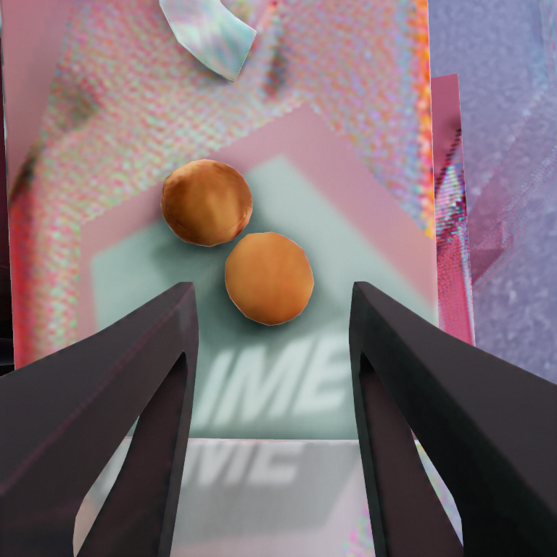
What distance is the orange ball located at 272,260 from the camera at? [millimeters]
around 123 millimetres
Which is the far one, point 536,551 or point 148,164?
point 148,164
what depth is point 341,373 at
[millimeters]
around 129 millimetres
Is point 159,521 less than 40 millimetres out from the lens?
nope
What's the distance to point 281,175 from the camera position? [millimeters]
around 135 millimetres
